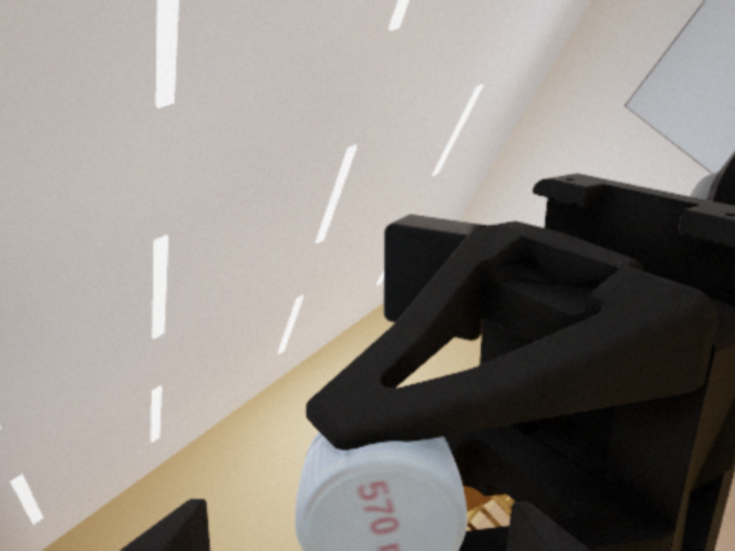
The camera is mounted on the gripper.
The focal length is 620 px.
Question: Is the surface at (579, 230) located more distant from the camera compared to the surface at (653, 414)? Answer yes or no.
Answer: Yes

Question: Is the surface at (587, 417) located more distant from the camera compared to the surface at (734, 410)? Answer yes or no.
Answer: Yes

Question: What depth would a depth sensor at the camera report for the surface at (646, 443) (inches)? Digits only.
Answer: 5.7

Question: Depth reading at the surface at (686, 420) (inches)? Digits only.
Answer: 5.3

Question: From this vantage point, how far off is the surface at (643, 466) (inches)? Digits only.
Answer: 5.7

